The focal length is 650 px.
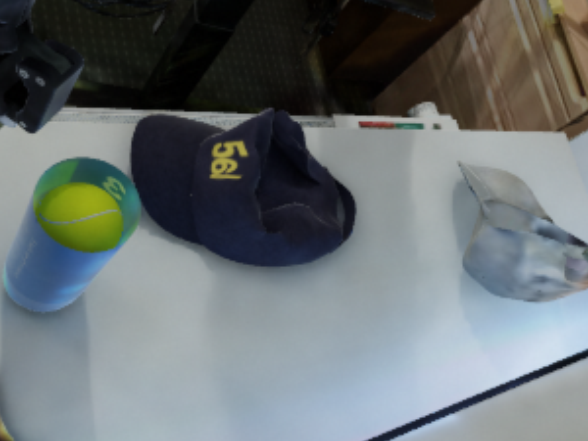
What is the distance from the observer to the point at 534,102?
148.6 centimetres

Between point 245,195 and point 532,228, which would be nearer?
point 245,195

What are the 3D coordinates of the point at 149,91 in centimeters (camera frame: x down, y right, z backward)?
(-28.9, -31.7, -149.9)

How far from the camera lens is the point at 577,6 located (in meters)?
1.444

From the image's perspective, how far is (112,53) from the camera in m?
1.697

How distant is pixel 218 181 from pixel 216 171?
0.049ft

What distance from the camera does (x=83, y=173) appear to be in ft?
1.758

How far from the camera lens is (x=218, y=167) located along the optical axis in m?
0.731

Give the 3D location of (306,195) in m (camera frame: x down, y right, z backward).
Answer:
(-0.032, 0.017, -0.824)

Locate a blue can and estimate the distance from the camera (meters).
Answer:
(53, 277), 0.541 meters

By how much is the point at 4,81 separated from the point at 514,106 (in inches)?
53.27

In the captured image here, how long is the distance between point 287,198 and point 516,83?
3.080ft

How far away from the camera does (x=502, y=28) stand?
1.537 m

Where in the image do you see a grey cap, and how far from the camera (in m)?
[530,265], 0.820 m

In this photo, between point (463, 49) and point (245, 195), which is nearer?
point (245, 195)

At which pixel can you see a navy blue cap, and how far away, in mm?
(240, 195), 712 mm

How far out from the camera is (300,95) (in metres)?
1.943

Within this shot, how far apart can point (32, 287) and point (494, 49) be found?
1312 mm

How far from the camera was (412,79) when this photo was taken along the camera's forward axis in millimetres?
1862
